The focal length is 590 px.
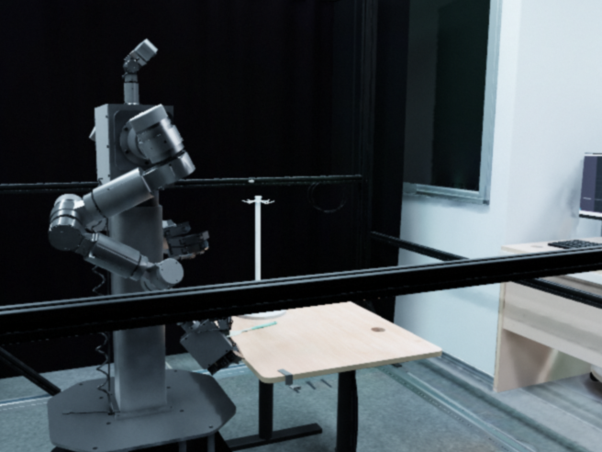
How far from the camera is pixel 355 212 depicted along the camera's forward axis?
3.523 metres

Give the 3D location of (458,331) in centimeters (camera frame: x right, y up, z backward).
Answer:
(85.1, -56.9, -323.0)

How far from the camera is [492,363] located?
3.004 m

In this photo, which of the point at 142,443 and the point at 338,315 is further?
the point at 338,315

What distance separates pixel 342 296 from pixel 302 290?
0.234 ft

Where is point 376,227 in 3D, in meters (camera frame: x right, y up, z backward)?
(0.435, -0.008, -3.434)

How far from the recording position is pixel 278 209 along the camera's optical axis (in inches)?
138.48

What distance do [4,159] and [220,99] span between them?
116.3 cm

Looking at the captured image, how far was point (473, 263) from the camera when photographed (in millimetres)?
1034

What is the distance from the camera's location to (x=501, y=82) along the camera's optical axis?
2.855 meters

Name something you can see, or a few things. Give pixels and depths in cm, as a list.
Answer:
- white hook stand (258, 267): 216.3 cm

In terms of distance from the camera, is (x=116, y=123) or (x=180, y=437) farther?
(x=180, y=437)

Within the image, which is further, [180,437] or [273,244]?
[273,244]

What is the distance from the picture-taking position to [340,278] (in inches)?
36.02

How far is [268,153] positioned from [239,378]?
1286 mm

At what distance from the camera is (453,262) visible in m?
1.041

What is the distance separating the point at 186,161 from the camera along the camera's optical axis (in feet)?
4.518

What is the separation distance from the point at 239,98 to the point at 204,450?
2.022 m
